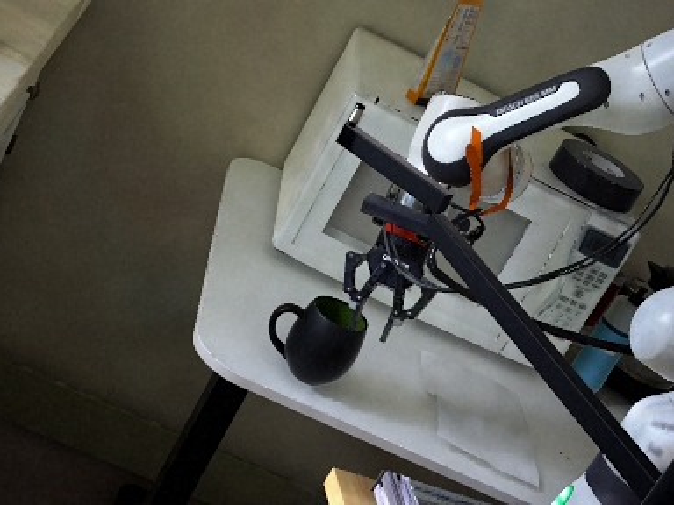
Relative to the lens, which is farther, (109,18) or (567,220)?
(109,18)

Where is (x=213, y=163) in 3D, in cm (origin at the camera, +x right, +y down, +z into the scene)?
(-23.4, -16.8, 268.4)

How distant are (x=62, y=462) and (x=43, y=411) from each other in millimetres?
112

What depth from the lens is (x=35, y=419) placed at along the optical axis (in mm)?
2906

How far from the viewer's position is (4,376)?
286.2cm

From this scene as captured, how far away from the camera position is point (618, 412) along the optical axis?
2.466 metres

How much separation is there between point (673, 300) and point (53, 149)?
138.9 cm

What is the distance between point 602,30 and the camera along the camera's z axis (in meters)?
2.573

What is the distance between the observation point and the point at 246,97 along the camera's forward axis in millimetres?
2628

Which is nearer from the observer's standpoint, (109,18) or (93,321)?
(109,18)

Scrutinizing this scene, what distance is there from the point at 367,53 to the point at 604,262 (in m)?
0.540

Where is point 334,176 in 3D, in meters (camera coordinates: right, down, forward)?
(-0.004, -0.122, 2.268)

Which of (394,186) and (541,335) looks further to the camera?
(394,186)

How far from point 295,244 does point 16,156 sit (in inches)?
26.24

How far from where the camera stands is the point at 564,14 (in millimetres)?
2561

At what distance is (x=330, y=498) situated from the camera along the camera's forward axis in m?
1.834

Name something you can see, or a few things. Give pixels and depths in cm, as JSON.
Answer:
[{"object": "black mug", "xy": [325, 318], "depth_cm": 196.4}, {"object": "paper towel", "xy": [485, 430], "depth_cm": 215.4}, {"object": "black tape roll", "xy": [574, 158], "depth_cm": 232.2}]

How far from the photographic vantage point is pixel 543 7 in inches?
100.62
